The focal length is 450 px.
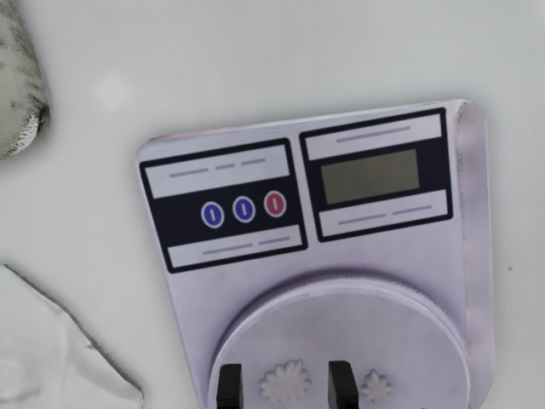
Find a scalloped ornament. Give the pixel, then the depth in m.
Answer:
(281,387), 0.230 m

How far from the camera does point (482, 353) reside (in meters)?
0.25

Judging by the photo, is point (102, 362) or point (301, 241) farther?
point (102, 362)

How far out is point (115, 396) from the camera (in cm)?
26.2

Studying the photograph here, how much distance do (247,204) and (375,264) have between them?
0.239 feet

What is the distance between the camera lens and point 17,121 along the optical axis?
20.7 cm

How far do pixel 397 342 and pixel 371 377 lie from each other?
2.3 centimetres

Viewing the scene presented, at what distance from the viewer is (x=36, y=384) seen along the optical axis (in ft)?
0.85

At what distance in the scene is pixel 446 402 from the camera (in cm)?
23.9

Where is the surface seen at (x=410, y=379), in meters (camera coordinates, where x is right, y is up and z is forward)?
(0.071, -0.090, 0.234)

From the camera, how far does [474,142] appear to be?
21.5 centimetres

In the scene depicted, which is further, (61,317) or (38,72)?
(61,317)

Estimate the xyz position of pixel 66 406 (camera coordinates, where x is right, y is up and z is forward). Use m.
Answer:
(-0.117, -0.115, 0.257)

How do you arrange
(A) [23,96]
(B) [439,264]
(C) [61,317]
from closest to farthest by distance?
(A) [23,96]
(B) [439,264]
(C) [61,317]

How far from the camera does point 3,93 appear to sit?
20.3 cm

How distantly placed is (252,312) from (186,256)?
0.05m

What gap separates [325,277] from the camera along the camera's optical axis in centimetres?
23.4

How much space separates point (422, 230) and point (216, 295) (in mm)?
110
